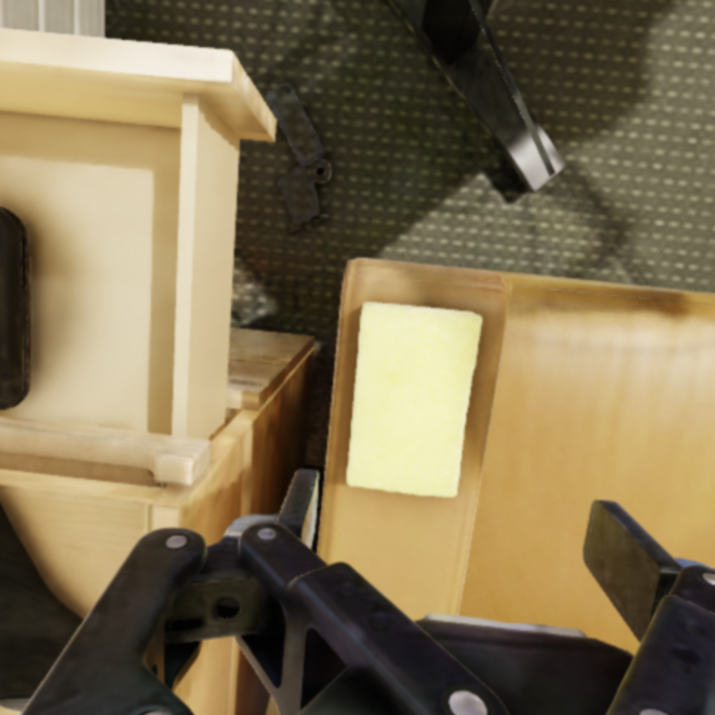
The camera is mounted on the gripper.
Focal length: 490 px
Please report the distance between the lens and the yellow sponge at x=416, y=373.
28.4 cm
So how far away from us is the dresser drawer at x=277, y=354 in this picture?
69.4 cm
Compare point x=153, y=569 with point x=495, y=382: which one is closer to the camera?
point x=153, y=569
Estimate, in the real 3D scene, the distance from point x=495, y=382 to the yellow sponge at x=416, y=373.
5.8 cm
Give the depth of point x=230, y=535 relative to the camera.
11.7 cm
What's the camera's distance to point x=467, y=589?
60.9 cm
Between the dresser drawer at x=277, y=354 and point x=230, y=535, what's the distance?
58.5 cm
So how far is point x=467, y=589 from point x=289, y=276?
65.5 cm
